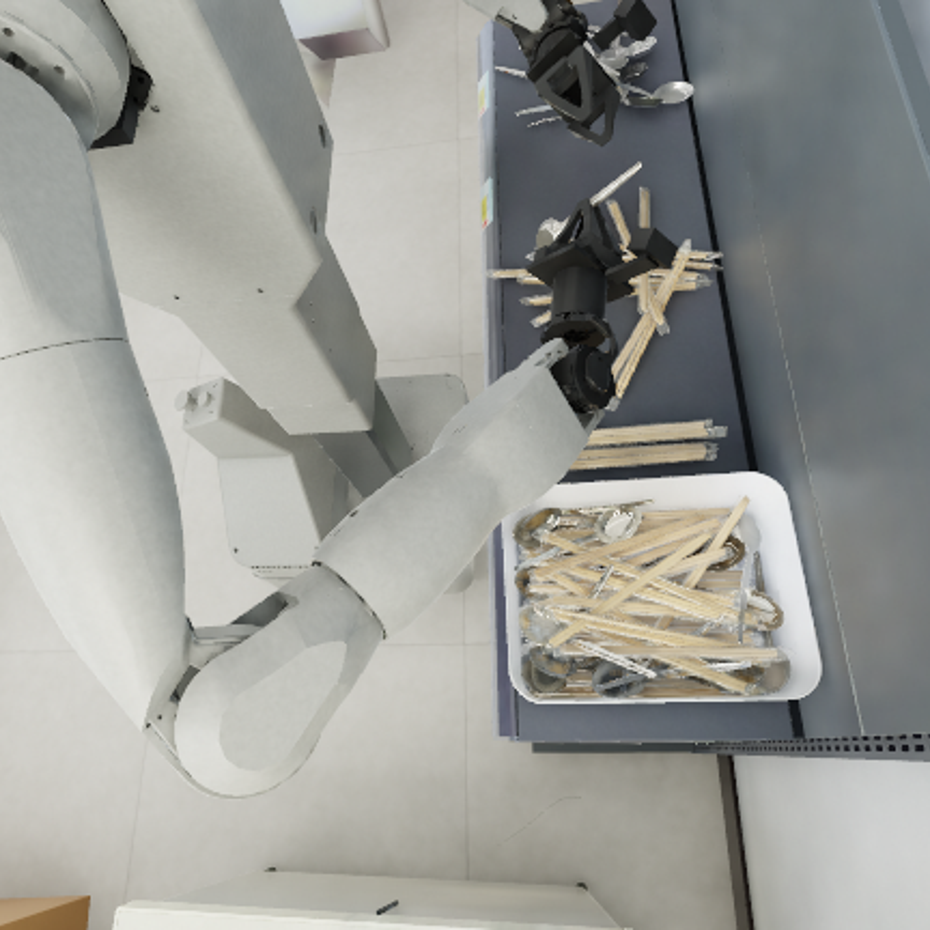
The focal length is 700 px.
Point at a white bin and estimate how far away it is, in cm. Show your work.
Pixel: (786, 580)
Edge pixels: (506, 597), (804, 583)
Apparent size = √((804 − 506)² + (597 − 583)²) = 298 px
True size ≈ 32.0 cm
Distance from the camera = focal length × true size / apparent size = 700 × 32.0 / 298 = 75.2 cm
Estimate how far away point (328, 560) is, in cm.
55.8
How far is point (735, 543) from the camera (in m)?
0.815
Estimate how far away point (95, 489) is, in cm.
44.8
